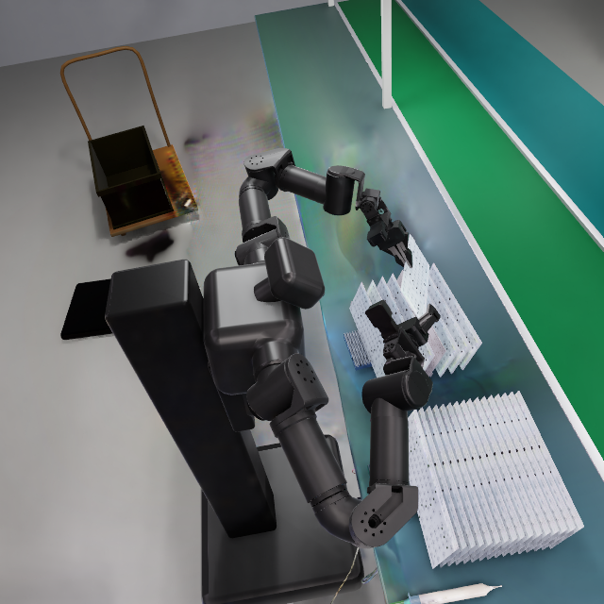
[request] Depth ordering question: the white glue tube near (x=448, y=597) in front of the spot at pixel (x=380, y=408) relative to the camera? Answer yes or no.
[reply] No
[request] Depth ordering question: the spot at pixel (x=521, y=359) in front of the spot at pixel (x=366, y=256) relative to the camera? Answer yes or no.
[reply] Yes
[request] Depth ordering question: the spot at pixel (x=409, y=110) in front of the spot at pixel (x=258, y=555) relative to the camera? Answer yes or no.
[reply] No
[request] Depth ordering question: the spot at pixel (x=220, y=587) in front of the spot at pixel (x=391, y=173) relative to the camera? Answer yes or no.
[reply] Yes
[request] How far apart are the white glue tube near (x=448, y=597) and the spot at pixel (x=220, y=587) in real space, point to point? Answer in feet. Just the number.
[reply] 3.0
[request] how far between the spot at pixel (x=380, y=408) and the spot at pixel (x=521, y=359)
Answer in feet. Just the number.
[reply] 2.7
[request] Taking depth into account, what's the distance between the spot at pixel (x=391, y=173) and the spot at pixel (x=409, y=110)? Answer in feet. Just the number.
[reply] 2.0
